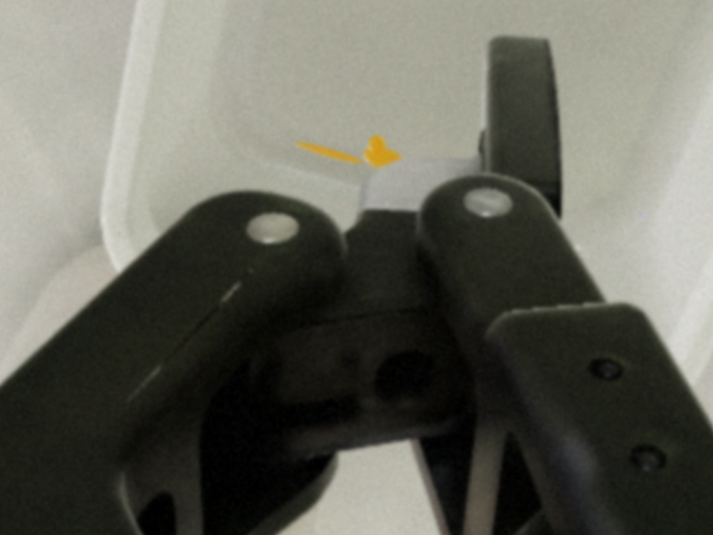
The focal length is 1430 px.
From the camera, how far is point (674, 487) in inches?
3.43

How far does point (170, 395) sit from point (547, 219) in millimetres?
37

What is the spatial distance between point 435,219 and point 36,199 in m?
0.184

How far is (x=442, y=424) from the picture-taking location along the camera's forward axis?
129 millimetres

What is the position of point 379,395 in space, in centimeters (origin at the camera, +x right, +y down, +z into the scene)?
(0.2, 1.1, 12.5)

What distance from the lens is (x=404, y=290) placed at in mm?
122

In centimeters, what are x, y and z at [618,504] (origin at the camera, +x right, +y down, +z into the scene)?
(1.6, 1.4, 8.5)

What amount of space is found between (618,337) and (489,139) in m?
0.045

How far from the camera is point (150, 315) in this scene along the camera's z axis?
10.9cm

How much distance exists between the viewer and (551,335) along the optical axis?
0.100 metres

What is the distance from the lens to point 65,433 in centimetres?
9.7

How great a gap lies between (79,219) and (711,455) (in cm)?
21.8

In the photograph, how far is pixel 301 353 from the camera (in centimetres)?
12.0

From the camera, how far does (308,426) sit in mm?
125

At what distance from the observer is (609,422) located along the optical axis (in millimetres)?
92

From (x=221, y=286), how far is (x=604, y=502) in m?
0.039

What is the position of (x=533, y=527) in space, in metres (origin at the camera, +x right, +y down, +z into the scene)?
(0.012, 0.017, 0.096)
